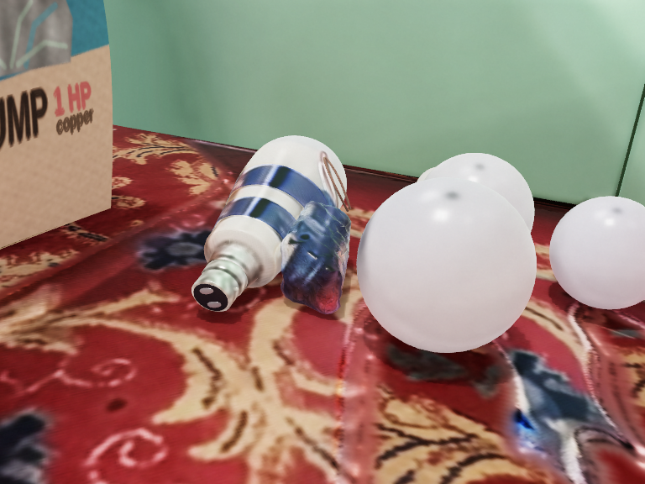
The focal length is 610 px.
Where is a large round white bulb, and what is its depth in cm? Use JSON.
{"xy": [432, 286], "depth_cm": 24.9}
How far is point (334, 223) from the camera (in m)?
0.333
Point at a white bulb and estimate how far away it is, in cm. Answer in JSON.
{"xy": [285, 188], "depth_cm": 34.4}
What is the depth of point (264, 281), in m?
0.327
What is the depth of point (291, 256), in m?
0.304
